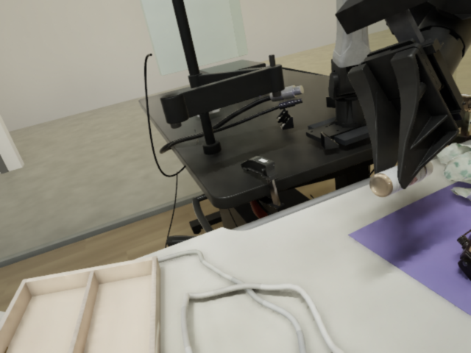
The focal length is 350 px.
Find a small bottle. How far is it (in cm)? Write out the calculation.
Location: (378, 182)
Edge pixels: (381, 171), (390, 194)
Span in pixels = √((390 - 381)² + (194 - 171)²) = 25 px
True span ≈ 2.4 cm
Depth = focal length · true span / span in pixels = 350 · 2.4 / 25 = 33.6 cm
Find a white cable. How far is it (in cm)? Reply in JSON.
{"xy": [278, 308], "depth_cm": 40.8}
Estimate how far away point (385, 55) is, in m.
0.333
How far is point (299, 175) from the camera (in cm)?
68.7
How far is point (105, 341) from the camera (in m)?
0.412
